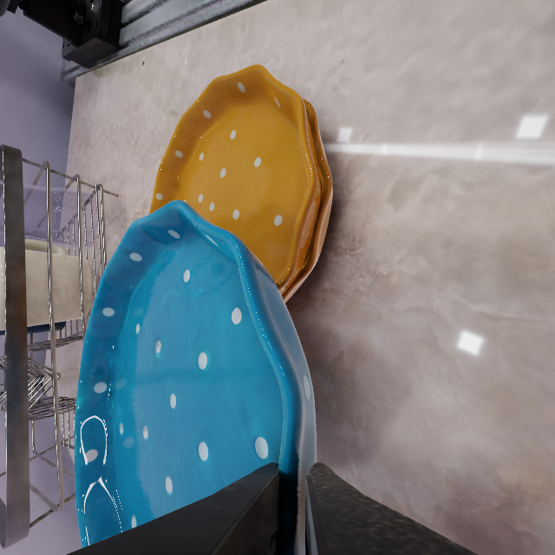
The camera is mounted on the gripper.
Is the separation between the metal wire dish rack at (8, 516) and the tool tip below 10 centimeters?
no

